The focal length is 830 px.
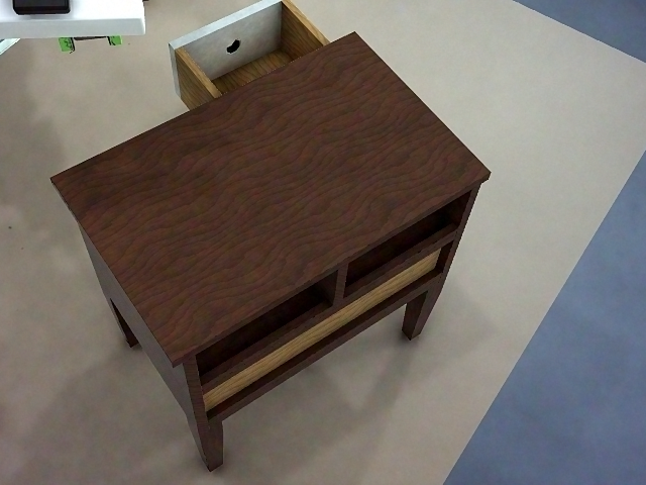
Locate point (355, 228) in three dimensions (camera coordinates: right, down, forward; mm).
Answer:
(20, -8, 497)

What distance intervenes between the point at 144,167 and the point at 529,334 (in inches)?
15.19

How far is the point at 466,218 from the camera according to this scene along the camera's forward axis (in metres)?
0.562

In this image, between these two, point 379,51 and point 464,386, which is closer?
point 464,386

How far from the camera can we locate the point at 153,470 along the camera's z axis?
25.62 inches

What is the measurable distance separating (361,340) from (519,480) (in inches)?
38.80

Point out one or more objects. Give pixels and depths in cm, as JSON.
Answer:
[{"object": "chest", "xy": [331, 217], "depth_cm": 50.0}]

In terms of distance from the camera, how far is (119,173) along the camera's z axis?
509mm

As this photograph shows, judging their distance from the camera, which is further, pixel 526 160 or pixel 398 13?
pixel 398 13

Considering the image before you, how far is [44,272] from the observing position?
0.736 m

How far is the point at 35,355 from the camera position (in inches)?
27.38

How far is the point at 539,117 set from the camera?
861 mm

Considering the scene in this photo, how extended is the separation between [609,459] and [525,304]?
0.999 metres

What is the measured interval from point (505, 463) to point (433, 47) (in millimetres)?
957

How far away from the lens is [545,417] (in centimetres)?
163.6

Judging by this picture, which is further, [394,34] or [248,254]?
[394,34]

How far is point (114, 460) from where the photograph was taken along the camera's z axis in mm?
653

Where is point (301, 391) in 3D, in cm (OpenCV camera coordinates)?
(-1.8, 12.4, 69.1)
